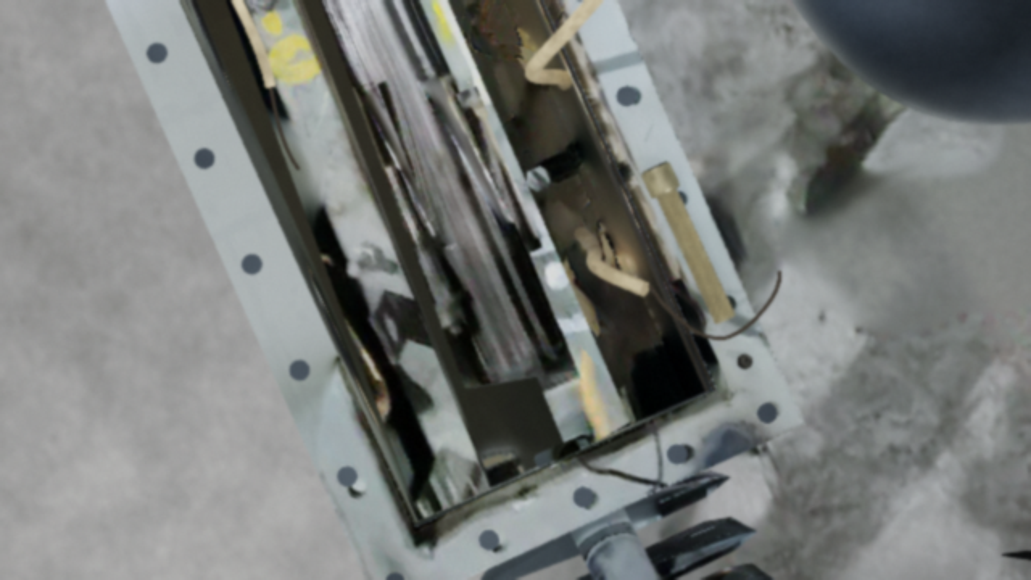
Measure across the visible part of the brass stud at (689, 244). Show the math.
True size ≈ 12.0 cm
Edge pixels: (654, 166), (724, 322)
Apparent size = sqrt((724 - 654)^2 + (322 - 166)^2) = 171 px
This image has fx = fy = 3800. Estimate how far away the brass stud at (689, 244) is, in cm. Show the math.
Distance from the camera = focal length * true size / apparent size = 3800 * 12.0 / 171 = 266.7 cm
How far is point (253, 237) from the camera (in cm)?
269.1
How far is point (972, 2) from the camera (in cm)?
306.5
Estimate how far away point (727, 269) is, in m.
2.683
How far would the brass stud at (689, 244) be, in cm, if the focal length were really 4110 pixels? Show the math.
Distance from the camera = focal length * true size / apparent size = 4110 * 12.0 / 171 = 288.4 cm
